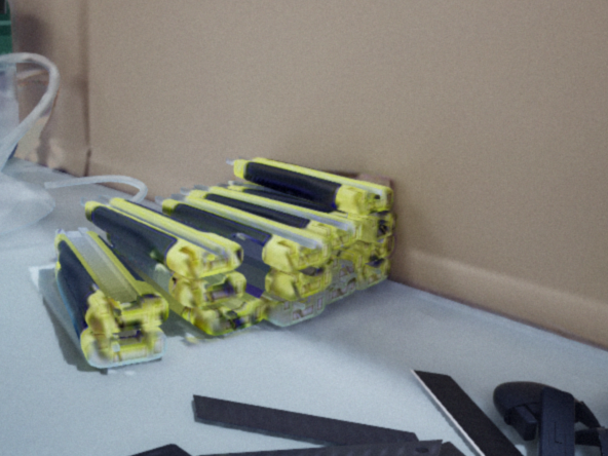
Camera-to-surface at <283, 271> range?
=> about 0.396 m
Of the yellow utility knife at <313, 182> and the surface at <280, 309>, which sits deeper in the scene?
=> the yellow utility knife at <313, 182>
Tell me the distance from the viewpoint to the surface at <104, 177>.
=> about 0.570 m
Estimate how far from the lens the surface at <317, 266> is.
=> about 0.408 m
How far back from the lens is the surface at <193, 259>?
=> about 0.372 m
How far off is the surface at <104, 350> from whoever took this picture?
=> about 0.340 m
